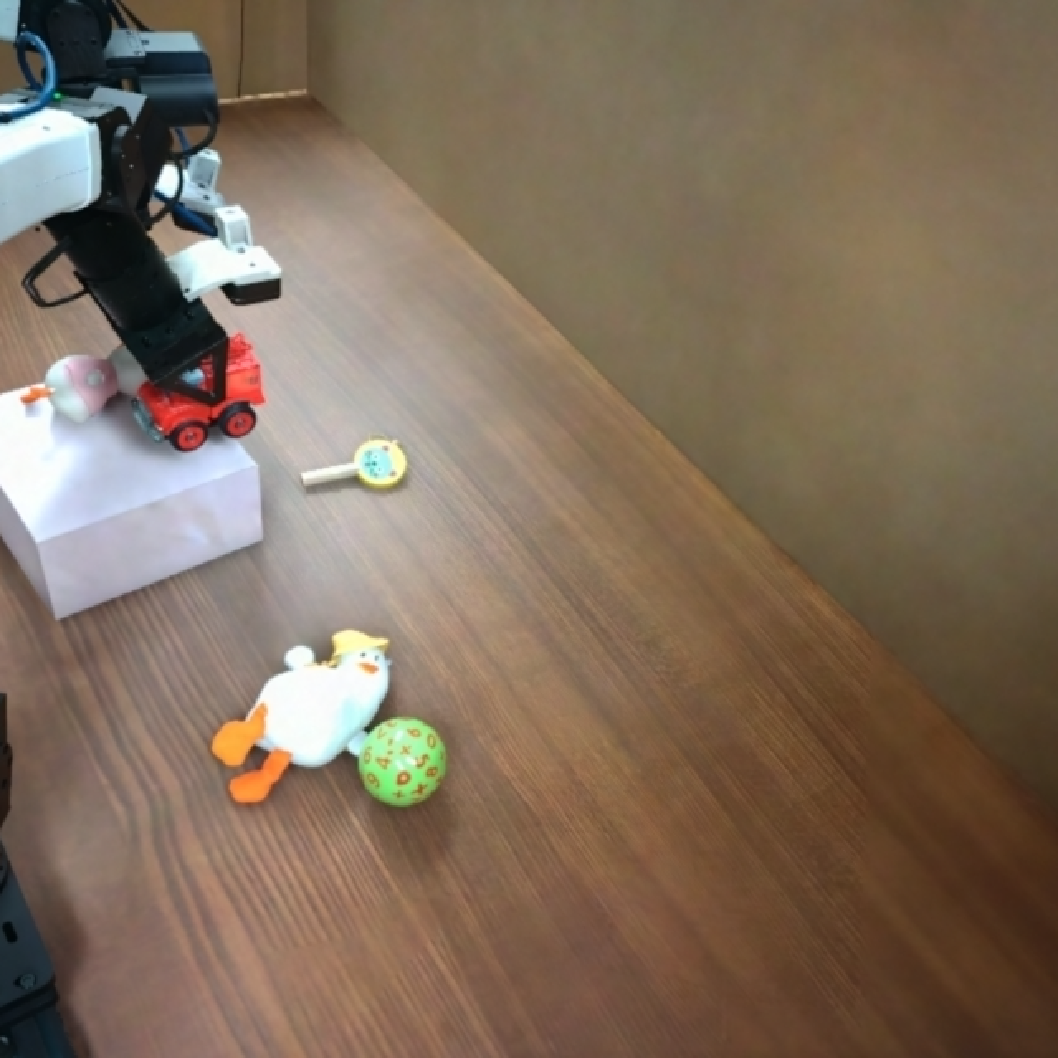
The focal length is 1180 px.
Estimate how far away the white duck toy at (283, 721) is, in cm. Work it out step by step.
True size ≈ 14.8 cm
Endpoints: (213, 753), (388, 674)
Apparent size = √((388 − 213)² + (753 − 674)²) = 192 px
Depth = focal length × true size ÷ apparent size = 1180 × 14.8 ÷ 192 = 91.0 cm
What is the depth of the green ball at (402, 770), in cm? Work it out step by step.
True size ≈ 6.5 cm
Endpoints: (402, 717), (402, 805)
Apparent size = 805 − 717 = 88 px
Depth = focal length × true size ÷ apparent size = 1180 × 6.5 ÷ 88 = 87.2 cm
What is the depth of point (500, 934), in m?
0.85
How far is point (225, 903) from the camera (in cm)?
83.7
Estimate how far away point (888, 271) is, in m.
0.97
